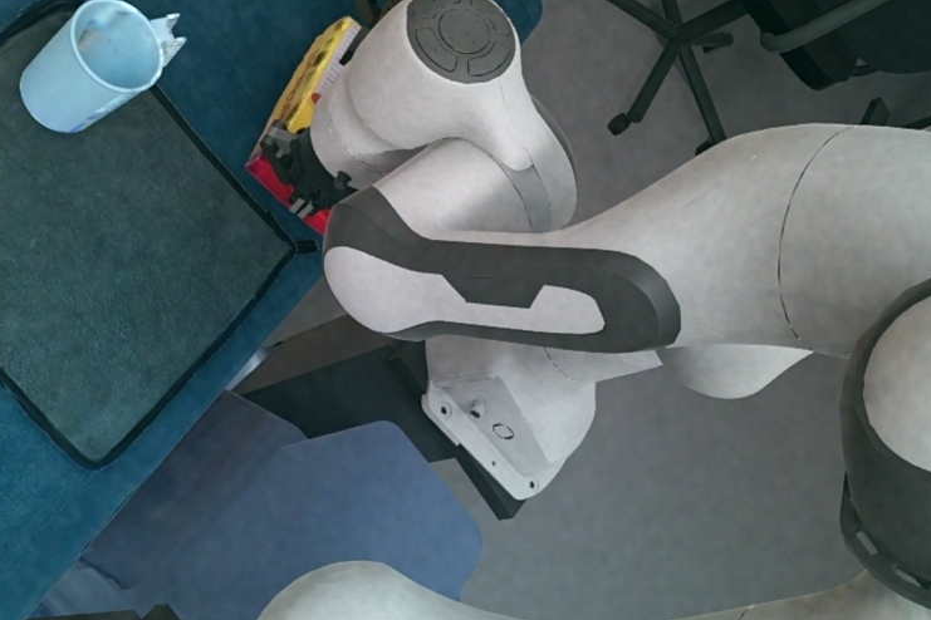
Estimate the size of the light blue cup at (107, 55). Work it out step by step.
True size ≈ 12.0 cm
Opposite edges: (45, 125), (143, 15)
Apparent size = √((143 − 45)² + (125 − 15)²) = 147 px
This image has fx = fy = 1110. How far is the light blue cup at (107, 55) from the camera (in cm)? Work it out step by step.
Depth = focal length × true size / apparent size = 1110 × 12.0 / 147 = 90.6 cm
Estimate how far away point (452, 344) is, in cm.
105.9
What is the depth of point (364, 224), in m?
0.655
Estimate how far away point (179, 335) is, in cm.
92.3
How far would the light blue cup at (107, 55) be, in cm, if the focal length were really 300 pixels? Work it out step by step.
Depth = focal length × true size / apparent size = 300 × 12.0 / 147 = 24.5 cm
